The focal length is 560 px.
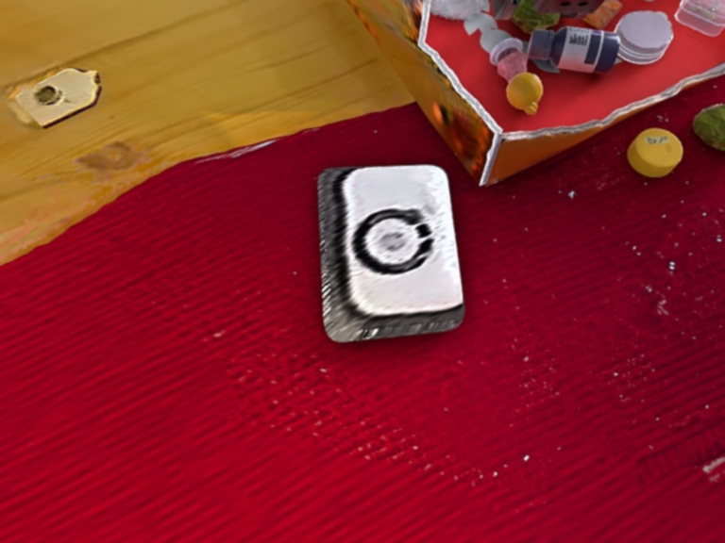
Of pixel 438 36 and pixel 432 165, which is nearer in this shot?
pixel 432 165

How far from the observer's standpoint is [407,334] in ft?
1.072

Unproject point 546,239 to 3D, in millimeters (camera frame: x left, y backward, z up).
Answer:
(-117, -357, 20)

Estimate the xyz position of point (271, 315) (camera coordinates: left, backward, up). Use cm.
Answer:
(5.6, -34.1, -2.7)

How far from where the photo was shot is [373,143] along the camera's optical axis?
38.7cm

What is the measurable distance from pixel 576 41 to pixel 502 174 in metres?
0.108

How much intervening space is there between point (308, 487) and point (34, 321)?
0.196 metres

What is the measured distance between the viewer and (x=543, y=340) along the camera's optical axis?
33.2 cm

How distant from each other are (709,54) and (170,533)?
469 millimetres

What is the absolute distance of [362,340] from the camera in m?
0.334

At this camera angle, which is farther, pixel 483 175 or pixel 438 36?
pixel 438 36

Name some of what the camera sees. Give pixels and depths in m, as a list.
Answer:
- flat cream tag (81,84): 0.410 m
- purple bottle (591,48): 0.375 m
- yellow bottle cap (654,149): 0.365 m
- pale round container (632,27): 0.394 m

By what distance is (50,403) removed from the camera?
12.75 inches

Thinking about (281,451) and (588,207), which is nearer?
(281,451)

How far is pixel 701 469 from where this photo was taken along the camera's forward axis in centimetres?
30.4

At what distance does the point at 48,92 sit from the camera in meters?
0.408

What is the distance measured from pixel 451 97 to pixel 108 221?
0.236 m

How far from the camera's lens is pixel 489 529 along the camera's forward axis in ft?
0.968
